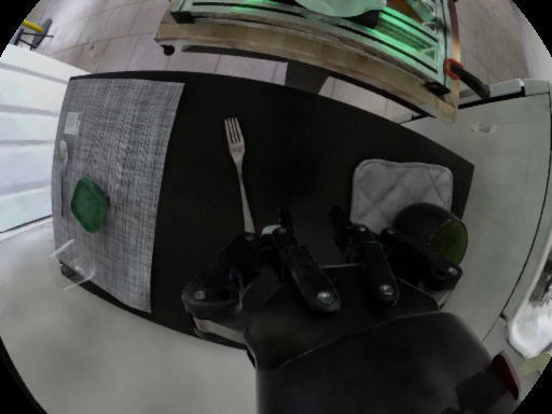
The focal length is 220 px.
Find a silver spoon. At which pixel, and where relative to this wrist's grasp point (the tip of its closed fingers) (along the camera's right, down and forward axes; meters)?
(65,159), offset (-0.479, -0.112, 0.128)

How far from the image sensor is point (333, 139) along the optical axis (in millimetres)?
303

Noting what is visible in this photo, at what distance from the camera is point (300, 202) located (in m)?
0.32

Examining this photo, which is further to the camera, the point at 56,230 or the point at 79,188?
the point at 56,230

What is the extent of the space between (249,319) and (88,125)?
46.2 centimetres

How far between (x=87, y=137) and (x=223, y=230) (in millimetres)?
335

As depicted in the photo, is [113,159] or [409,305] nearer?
[409,305]

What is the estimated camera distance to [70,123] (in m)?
0.28

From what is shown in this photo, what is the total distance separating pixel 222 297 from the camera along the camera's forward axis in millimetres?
81

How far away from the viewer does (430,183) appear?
30.6 centimetres

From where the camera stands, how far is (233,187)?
0.32m

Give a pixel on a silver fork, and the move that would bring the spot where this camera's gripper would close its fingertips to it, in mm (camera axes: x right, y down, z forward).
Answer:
(238, 151), offset (-80, -89, 133)

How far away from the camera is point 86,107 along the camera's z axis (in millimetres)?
281

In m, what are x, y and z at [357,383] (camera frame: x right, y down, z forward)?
(0.015, 0.033, 0.029)

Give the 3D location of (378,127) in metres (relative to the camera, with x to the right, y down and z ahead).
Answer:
(0.162, -0.124, 0.298)

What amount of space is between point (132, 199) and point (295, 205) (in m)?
0.28

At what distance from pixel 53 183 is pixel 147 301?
0.36m

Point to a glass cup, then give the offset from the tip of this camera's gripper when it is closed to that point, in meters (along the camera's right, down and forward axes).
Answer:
(71, 271), offset (-0.393, 0.107, 0.081)

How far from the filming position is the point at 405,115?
2.648 ft

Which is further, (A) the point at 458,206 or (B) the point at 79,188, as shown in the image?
(A) the point at 458,206
